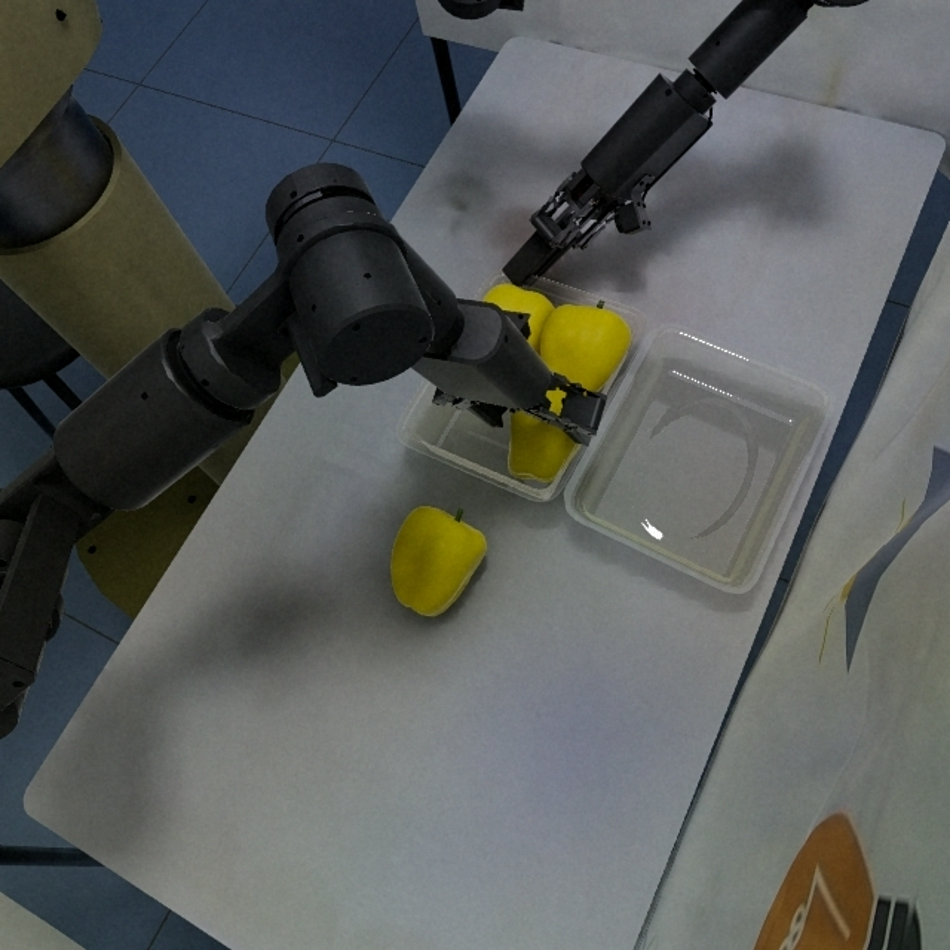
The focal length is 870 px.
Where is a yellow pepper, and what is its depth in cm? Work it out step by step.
Position in the image: (423, 554)
Opposite edges: (403, 604), (462, 509)
Apparent size = sqrt((462 - 403)^2 + (604 - 509)^2) = 112 px
True size: about 9.3 cm
Depth = focal length * true size / apparent size = 870 * 9.3 / 112 = 72.2 cm
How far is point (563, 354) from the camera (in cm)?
76.2
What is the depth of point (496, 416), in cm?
75.9
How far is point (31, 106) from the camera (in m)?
0.603
